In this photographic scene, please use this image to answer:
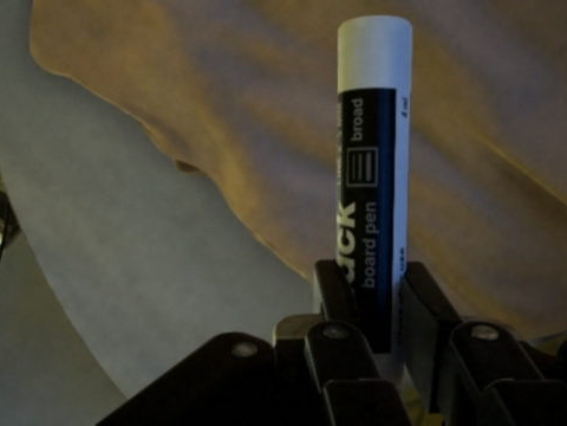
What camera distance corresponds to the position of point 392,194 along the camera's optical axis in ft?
0.515

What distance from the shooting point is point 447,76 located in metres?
0.220

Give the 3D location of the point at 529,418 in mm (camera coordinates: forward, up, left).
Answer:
(95, -30, -36)

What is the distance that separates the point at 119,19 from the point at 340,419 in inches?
8.02

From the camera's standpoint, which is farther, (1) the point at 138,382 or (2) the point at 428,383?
(1) the point at 138,382

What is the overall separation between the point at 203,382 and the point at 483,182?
0.571ft

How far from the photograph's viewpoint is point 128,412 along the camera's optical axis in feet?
0.326

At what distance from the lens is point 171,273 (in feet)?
1.329

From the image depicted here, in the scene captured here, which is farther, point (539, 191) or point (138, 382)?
point (138, 382)

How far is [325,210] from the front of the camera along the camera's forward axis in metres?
0.283

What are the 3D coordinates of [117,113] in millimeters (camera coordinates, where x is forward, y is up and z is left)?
(312, 49, 81)

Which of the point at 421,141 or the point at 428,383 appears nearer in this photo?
the point at 428,383

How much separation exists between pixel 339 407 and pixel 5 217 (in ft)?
6.061

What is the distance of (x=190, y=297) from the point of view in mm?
418

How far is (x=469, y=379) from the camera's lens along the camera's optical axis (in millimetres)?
116

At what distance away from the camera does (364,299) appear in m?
0.156

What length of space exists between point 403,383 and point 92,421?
1567 millimetres
